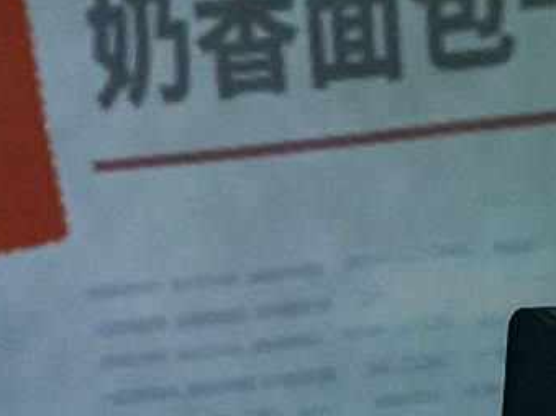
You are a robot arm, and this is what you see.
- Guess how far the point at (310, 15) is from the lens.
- approximately 0.107 metres
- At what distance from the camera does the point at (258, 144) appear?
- approximately 0.109 metres
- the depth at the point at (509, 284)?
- approximately 0.114 metres
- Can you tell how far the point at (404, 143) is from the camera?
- approximately 0.110 metres
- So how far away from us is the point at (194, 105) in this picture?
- approximately 0.108 metres
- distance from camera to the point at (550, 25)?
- approximately 0.108 metres
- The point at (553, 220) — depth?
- approximately 0.113 metres
